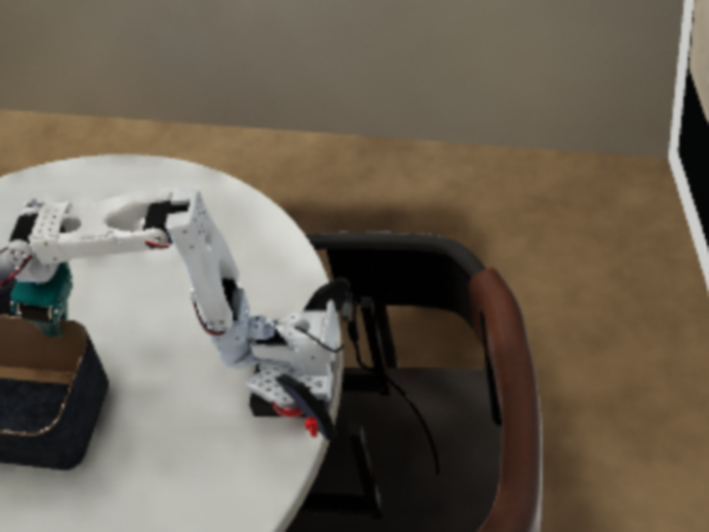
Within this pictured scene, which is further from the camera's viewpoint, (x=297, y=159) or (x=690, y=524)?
(x=297, y=159)

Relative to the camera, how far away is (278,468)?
98.4 cm

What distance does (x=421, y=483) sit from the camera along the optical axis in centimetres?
126.7

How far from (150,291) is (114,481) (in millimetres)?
250

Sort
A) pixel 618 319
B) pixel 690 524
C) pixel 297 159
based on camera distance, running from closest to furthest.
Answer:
pixel 690 524
pixel 618 319
pixel 297 159

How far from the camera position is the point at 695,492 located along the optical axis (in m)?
1.71

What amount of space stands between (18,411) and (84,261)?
0.23 meters

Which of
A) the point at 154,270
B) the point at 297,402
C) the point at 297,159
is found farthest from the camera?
the point at 297,159

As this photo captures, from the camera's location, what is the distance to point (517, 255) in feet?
6.84

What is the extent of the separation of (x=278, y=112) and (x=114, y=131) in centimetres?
47.9

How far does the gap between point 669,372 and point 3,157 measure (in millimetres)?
1735

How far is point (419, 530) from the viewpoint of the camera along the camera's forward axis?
1.23 meters

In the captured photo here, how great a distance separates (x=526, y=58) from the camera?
2.10m

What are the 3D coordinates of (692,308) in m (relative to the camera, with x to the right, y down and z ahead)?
(0.634, 0.076, 1.942)

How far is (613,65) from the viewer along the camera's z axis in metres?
2.05

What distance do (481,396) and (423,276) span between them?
0.677 feet

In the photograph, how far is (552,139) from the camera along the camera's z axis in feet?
7.39

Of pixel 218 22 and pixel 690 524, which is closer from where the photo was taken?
pixel 690 524

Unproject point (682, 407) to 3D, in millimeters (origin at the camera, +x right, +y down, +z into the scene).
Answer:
(567, 242, 1811)

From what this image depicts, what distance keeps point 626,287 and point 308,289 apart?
104.2cm

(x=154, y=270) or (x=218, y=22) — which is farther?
(x=218, y=22)

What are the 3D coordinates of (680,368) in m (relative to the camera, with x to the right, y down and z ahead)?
(0.582, 0.181, 1.861)

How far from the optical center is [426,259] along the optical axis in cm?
120.8
